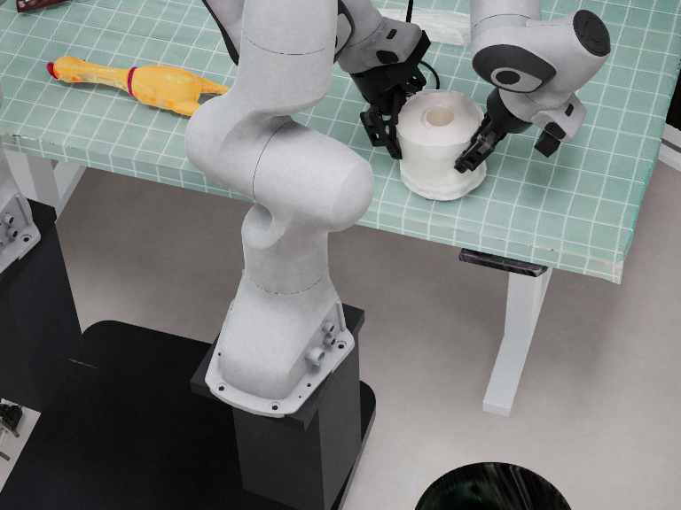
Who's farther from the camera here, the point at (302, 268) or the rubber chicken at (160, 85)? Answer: The rubber chicken at (160, 85)
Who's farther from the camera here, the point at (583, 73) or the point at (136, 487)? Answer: The point at (136, 487)
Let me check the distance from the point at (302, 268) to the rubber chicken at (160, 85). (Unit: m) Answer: 0.57 meters
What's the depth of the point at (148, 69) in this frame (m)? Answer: 2.55 meters
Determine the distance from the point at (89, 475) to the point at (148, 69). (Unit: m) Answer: 0.72 meters
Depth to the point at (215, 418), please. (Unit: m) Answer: 2.87 meters
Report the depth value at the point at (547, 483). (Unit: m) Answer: 2.60 meters
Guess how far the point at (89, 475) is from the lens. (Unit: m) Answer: 2.80 meters
